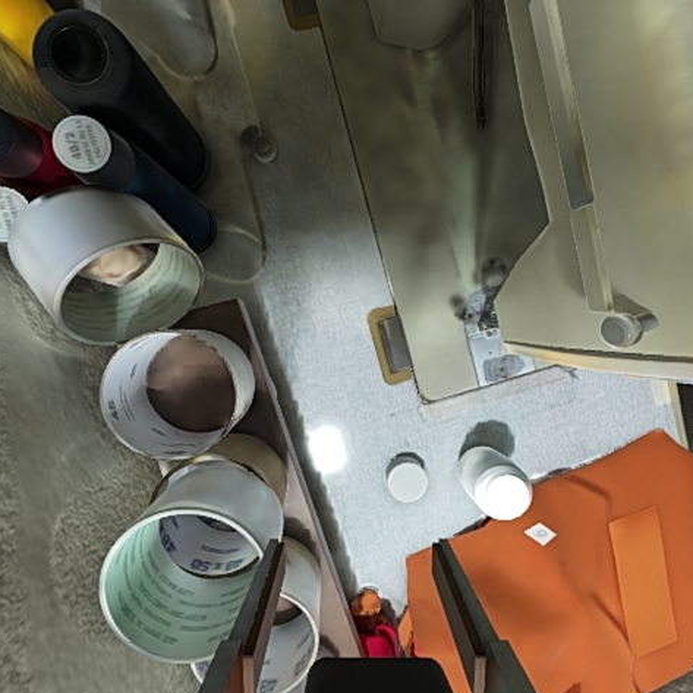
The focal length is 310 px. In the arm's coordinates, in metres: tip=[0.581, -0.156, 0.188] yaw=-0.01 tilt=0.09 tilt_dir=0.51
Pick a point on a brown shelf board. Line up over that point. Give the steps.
Brown shelf board: pixel (267, 413)
Going straight down, the gripper lands at: (338, 429)
Offset right in the image ≈ -0.059 m
Offset up in the image ≈ 0.036 m
Image right, in the arm's axes = (cos(yaw), sin(yaw)) = (cos(-0.01), sin(-0.01)) = (1.000, -0.010)
Image up, in the arm's axes = (-sin(yaw), cos(yaw)) = (0.010, 1.000)
Move = offset right × image right + offset up × image up = -0.059 × (1.000, -0.010) + 0.036 × (0.010, 1.000) = (-0.059, 0.037) m
Goal = tip + move = (0.581, -0.156) + (-0.059, 0.037) = (0.522, -0.119) m
Length of the move = √((-0.059)² + 0.037²) = 0.070 m
Lined up to begin with (within 0.02 m)? 0.070 ≥ 0.02, so no
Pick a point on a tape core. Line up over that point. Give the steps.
Tape core: pixel (208, 611)
Going straight down, the gripper lands at: (338, 429)
Offset right in the image ≈ -0.082 m
Offset up in the image ≈ -0.061 m
Image right, in the arm's axes = (cos(yaw), sin(yaw)) = (cos(-0.01), sin(-0.01)) = (1.000, -0.010)
Image up, in the arm's axes = (-sin(yaw), cos(yaw)) = (0.010, 1.000)
Move = offset right × image right + offset up × image up = -0.082 × (1.000, -0.010) + (-0.061) × (0.010, 1.000) = (-0.083, -0.060) m
Goal = tip + move = (0.581, -0.156) + (-0.083, -0.060) = (0.498, -0.216) m
Length of the move = √((-0.083)² + (-0.060)²) = 0.102 m
Lined up to begin with (within 0.02 m)? 0.102 ≥ 0.02, so no
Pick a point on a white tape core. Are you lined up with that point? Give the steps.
White tape core: pixel (158, 296)
Going straight down, the gripper lands at: (338, 429)
Offset right in the image ≈ -0.137 m
Offset up in the image ≈ 0.127 m
Image right, in the arm's axes = (cos(yaw), sin(yaw)) = (cos(-0.01), sin(-0.01)) = (1.000, -0.010)
Image up, in the arm's axes = (-sin(yaw), cos(yaw)) = (0.010, 1.000)
Move = offset right × image right + offset up × image up = -0.137 × (1.000, -0.010) + 0.127 × (0.010, 1.000) = (-0.136, 0.128) m
Goal = tip + move = (0.581, -0.156) + (-0.136, 0.128) = (0.445, -0.028) m
Length of the move = √((-0.136)² + 0.128²) = 0.187 m
Lined up (within 0.02 m)? 0.187 ≥ 0.02, so no
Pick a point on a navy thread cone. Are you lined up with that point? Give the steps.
Navy thread cone: pixel (78, 150)
Going straight down, the gripper lands at: (338, 429)
Offset right in the image ≈ -0.142 m
Offset up in the image ≈ 0.196 m
Image right, in the arm's axes = (cos(yaw), sin(yaw)) = (cos(-0.01), sin(-0.01)) = (1.000, -0.010)
Image up, in the arm's axes = (-sin(yaw), cos(yaw)) = (0.010, 1.000)
Move = offset right × image right + offset up × image up = -0.142 × (1.000, -0.010) + 0.196 × (0.010, 1.000) = (-0.140, 0.197) m
Goal = tip + move = (0.581, -0.156) + (-0.140, 0.197) = (0.441, 0.041) m
Length of the move = √((-0.140)² + 0.197²) = 0.242 m
Lined up (within 0.02 m)? 0.242 ≥ 0.02, so no
